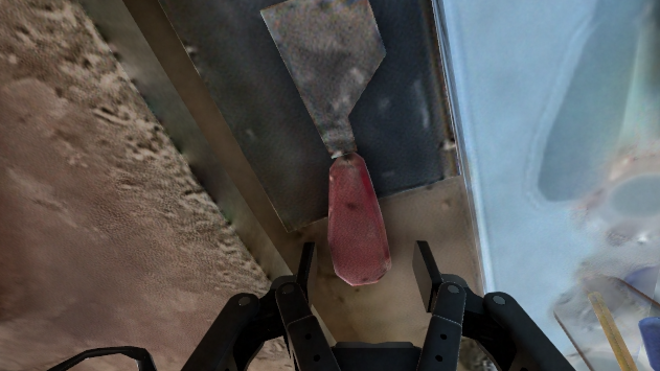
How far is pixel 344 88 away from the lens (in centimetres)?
11.5

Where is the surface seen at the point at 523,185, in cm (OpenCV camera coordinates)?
(10.6, 0.0, 13.9)

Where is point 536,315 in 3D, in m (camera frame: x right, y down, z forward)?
(0.152, 0.095, 0.181)

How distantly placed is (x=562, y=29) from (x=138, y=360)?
204mm

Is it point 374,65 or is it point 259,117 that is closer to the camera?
point 374,65

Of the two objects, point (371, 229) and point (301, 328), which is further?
point (371, 229)

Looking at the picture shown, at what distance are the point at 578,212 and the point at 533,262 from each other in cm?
4.0

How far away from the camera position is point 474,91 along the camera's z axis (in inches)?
4.73

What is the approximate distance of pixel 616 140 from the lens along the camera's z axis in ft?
0.41

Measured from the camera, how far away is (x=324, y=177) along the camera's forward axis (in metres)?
0.15

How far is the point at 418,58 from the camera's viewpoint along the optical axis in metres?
0.12

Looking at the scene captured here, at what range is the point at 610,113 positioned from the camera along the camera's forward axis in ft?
0.40

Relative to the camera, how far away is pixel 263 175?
0.15 meters

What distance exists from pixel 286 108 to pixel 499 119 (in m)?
0.10

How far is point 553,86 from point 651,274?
162mm

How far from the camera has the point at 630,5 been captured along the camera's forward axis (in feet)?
0.34

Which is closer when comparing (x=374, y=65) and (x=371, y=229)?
(x=374, y=65)

